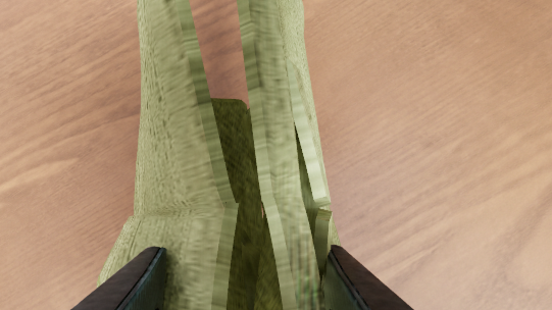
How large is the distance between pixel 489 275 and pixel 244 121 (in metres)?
0.20

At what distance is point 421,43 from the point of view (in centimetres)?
29.0

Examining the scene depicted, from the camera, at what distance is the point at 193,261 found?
8.4 centimetres

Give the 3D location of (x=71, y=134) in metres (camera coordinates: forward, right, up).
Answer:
(0.281, -0.152, 0.016)

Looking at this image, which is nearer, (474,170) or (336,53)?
(474,170)

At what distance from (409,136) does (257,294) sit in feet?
0.65

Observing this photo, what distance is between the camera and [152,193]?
4.17 inches

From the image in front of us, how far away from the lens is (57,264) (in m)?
0.25

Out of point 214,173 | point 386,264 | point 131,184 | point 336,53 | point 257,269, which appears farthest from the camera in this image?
point 336,53

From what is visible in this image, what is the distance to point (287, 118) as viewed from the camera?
8.5 cm

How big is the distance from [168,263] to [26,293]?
22.1 centimetres

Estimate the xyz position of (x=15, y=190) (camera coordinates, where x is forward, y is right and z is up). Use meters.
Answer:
(0.270, -0.189, -0.026)

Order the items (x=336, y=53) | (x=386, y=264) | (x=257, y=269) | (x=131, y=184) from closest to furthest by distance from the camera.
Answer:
1. (x=257, y=269)
2. (x=386, y=264)
3. (x=131, y=184)
4. (x=336, y=53)

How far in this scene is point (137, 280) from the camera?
0.07 m

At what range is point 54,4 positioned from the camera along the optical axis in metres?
0.32

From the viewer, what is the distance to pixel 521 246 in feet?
0.81

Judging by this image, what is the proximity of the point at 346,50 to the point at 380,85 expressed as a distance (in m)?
0.04

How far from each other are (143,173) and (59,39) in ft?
0.83

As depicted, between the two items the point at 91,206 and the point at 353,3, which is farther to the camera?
the point at 353,3

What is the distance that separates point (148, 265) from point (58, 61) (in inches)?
10.99

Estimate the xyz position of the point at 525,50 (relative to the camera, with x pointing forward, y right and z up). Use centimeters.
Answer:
(28.4, 16.9, 7.1)

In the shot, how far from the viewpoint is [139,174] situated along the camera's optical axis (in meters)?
0.12
